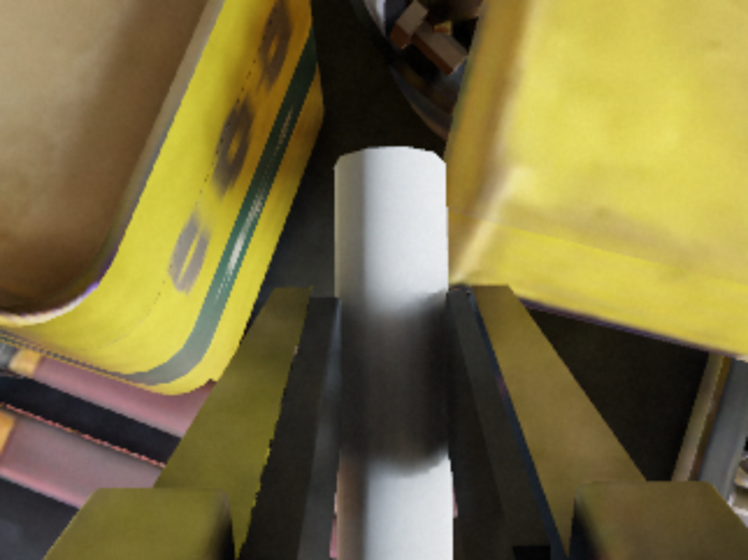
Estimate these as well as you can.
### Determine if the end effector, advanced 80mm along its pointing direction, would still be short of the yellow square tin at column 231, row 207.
Yes.

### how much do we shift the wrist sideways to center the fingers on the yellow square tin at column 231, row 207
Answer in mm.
Looks like 40mm left.

